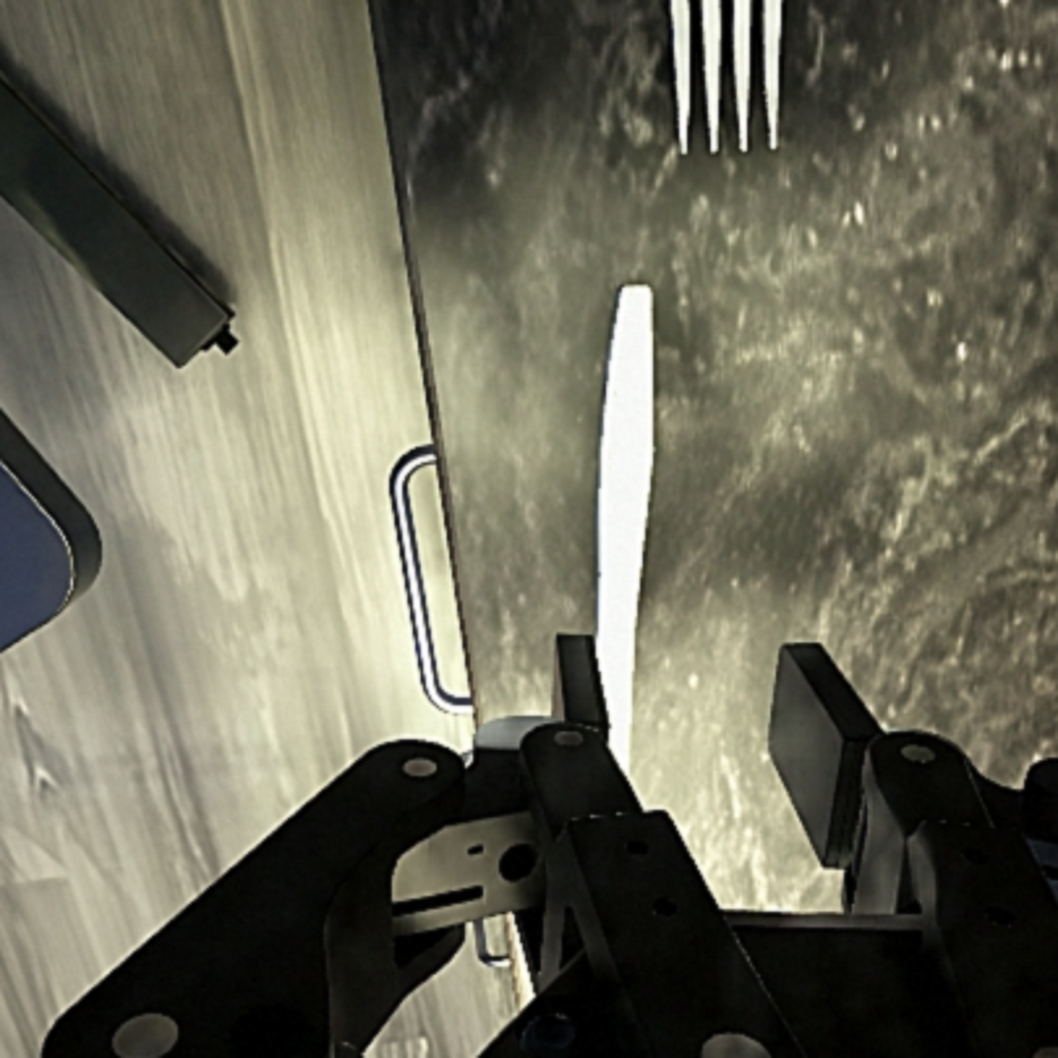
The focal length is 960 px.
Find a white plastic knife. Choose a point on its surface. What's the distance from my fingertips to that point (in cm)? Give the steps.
Where the fingertips would meet: at (678, 687), depth ≈ 17.2 cm
White plastic knife: at (620, 604), depth ≈ 22.9 cm
Ahead = object depth - fingertip depth = 22.9 - 17.2 = 5.7 cm
Right of the fingertips ≈ -0.5 cm
Down from the fingertips ≈ -1.6 cm
Distance = √(ahead² + right² + down²) = √(5.7² + (-0.5)² + (-1.6)²) = 5.9 cm
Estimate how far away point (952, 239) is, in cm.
21.0
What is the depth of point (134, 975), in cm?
8.4
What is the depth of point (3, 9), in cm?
86.8
